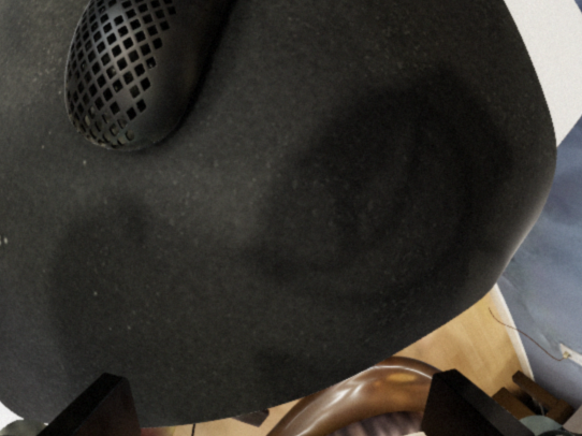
Tell me how far into the scene the black computer mouse at (115,62) sits, measured from the camera.
(a) 39 cm
(b) 9 cm
(c) 80 cm
(d) 19 cm
-> b
Tell me how far into the scene the spot at pixel (281,220) sits, measured from the camera.
(a) 30 cm
(b) 13 cm
(c) 46 cm
(d) 19 cm
-> b
Tell me how far into the scene the spot at pixel (451,92) sits, measured from the camera.
(a) 13 cm
(b) 21 cm
-> a
